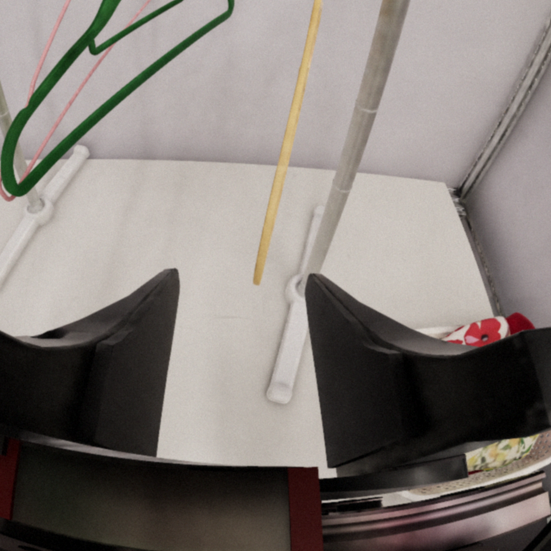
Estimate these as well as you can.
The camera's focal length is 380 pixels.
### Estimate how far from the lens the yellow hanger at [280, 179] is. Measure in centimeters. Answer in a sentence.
The z-distance from the camera to the yellow hanger at [280, 179] is 21.2 cm.

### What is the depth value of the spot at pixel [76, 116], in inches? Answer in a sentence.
In this image, the depth of the spot at pixel [76, 116] is roughly 25.6 in.

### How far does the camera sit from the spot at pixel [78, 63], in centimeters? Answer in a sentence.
The estimated depth of the spot at pixel [78, 63] from the camera is 54.8 cm.

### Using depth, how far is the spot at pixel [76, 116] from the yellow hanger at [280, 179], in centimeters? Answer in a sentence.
The straight-line distance between the spot at pixel [76, 116] and the yellow hanger at [280, 179] is 65.3 cm.

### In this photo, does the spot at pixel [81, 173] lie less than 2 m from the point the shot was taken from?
Yes.

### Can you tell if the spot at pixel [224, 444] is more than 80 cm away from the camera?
No.

